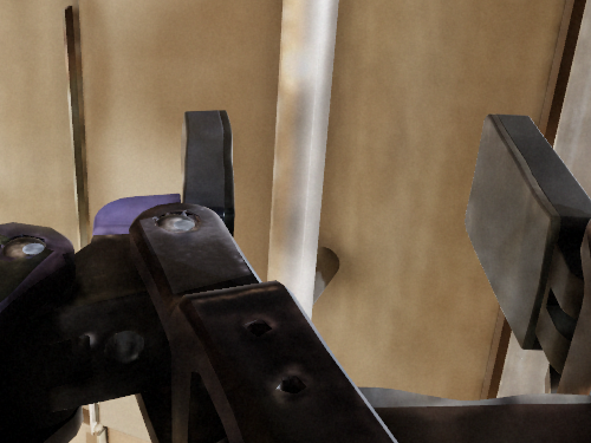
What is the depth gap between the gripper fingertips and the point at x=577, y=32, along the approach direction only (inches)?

3.1

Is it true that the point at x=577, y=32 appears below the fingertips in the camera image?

no

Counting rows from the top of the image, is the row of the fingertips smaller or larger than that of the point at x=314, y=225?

smaller

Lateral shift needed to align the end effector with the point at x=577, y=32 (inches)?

2.6 to the right

